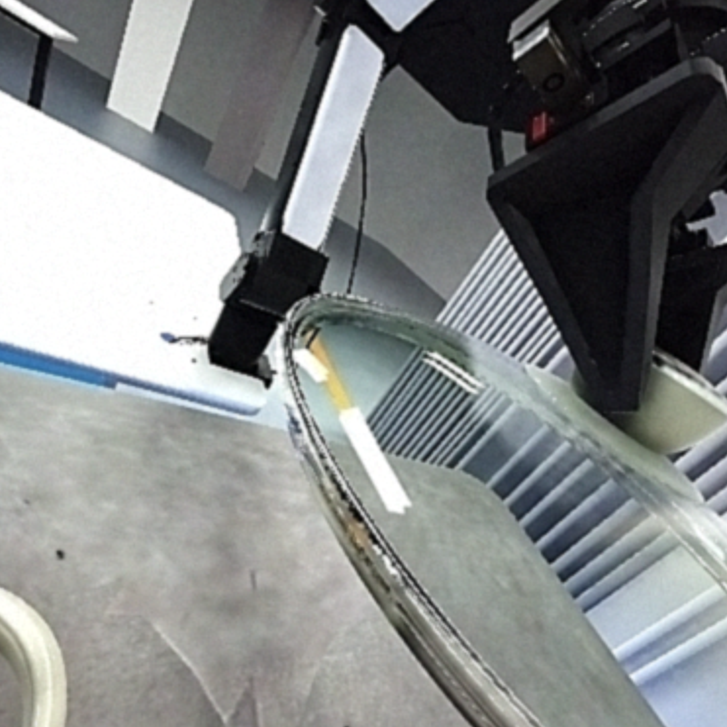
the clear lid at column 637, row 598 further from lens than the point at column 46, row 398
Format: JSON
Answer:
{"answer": false}
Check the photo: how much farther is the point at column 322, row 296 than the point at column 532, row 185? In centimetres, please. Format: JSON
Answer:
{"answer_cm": 2.6}
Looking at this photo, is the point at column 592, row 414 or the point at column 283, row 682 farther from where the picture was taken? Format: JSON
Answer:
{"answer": "point at column 283, row 682"}
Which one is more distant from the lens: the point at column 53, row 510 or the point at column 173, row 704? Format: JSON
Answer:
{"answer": "point at column 53, row 510"}
